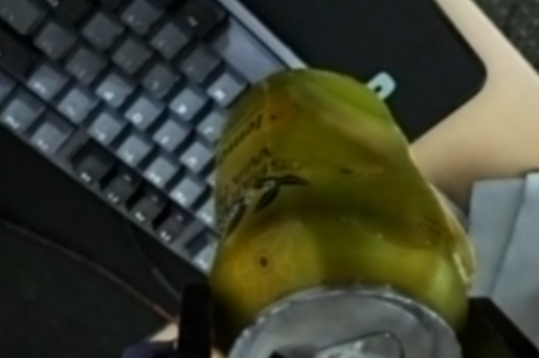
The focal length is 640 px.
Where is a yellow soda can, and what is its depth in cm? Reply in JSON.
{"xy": [301, 312], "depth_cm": 14.3}
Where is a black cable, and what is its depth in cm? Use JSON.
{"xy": [123, 221], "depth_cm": 40.1}
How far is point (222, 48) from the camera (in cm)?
32.2
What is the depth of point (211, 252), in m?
0.37
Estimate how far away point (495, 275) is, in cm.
42.3
